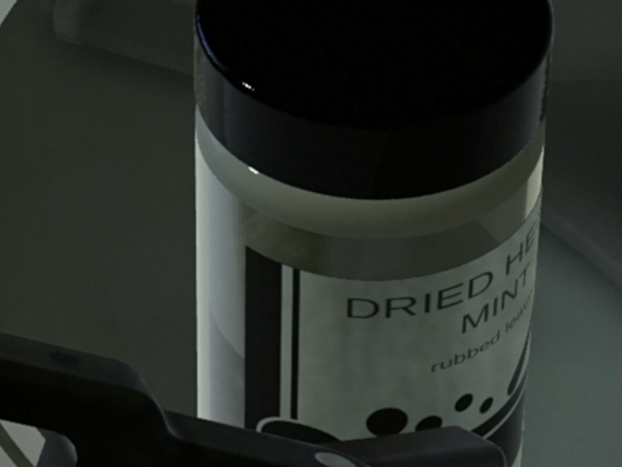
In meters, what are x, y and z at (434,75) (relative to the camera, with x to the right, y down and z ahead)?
(0.015, -0.019, 0.394)

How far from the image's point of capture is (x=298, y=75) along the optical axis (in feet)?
1.290

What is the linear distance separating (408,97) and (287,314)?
3.5cm

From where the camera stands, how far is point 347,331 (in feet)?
1.340

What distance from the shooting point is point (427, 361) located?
1.356 ft

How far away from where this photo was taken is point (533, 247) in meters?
0.420

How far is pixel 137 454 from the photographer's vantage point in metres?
0.317

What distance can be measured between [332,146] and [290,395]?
42 millimetres

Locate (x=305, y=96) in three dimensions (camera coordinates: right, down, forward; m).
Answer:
(-0.001, -0.016, 0.390)

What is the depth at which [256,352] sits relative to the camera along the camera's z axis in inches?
16.43

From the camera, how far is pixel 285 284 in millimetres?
407

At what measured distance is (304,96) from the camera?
39.0 cm

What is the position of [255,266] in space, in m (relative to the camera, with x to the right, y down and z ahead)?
(-0.007, 0.004, 0.408)

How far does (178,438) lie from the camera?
32.0 centimetres
